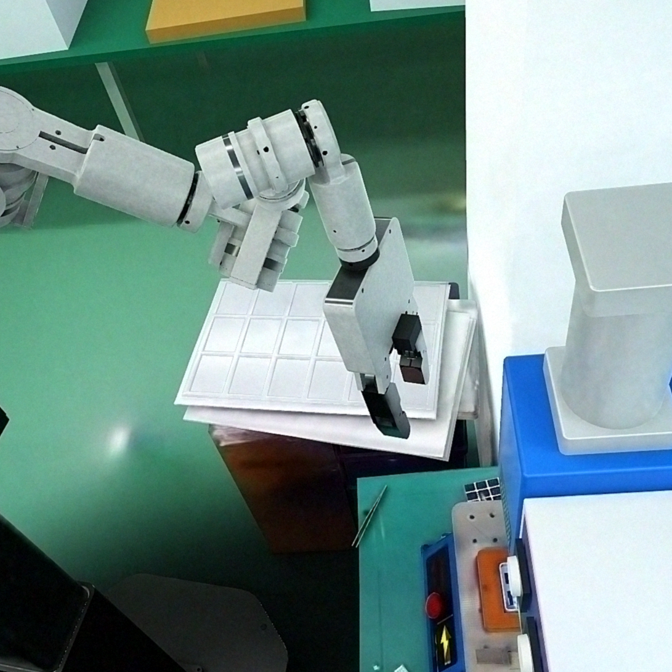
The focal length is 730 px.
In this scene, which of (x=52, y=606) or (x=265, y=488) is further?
(x=265, y=488)

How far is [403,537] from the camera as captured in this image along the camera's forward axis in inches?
46.32

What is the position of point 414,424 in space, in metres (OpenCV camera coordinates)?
(0.147, 0.167, 1.381)

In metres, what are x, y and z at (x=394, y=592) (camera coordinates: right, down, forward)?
(0.089, 0.392, 1.123)

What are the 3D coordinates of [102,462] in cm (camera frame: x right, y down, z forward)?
(-70.5, 38.3, 223.9)

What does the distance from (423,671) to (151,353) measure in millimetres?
1674

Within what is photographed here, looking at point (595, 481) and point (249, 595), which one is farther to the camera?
point (249, 595)

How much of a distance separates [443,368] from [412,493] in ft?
1.040

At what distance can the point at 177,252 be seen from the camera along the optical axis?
9.135 feet

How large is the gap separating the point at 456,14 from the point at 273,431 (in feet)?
4.584

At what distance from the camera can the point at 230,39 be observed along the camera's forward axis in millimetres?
2191

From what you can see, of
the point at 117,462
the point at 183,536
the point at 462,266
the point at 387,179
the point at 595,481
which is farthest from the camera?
the point at 387,179

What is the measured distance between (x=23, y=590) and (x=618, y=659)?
0.775 metres

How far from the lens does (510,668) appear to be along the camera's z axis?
3.057 ft

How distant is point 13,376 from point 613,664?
7.751 ft

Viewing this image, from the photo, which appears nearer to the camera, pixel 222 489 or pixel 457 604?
pixel 457 604

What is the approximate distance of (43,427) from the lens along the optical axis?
2.355m

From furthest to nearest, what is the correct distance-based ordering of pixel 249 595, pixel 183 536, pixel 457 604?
pixel 183 536, pixel 249 595, pixel 457 604

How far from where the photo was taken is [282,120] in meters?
0.686

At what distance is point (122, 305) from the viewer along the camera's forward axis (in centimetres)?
265.0

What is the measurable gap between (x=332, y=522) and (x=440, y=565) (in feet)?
2.534

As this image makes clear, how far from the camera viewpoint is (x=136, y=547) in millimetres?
2048

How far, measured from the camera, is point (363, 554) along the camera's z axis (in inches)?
45.99
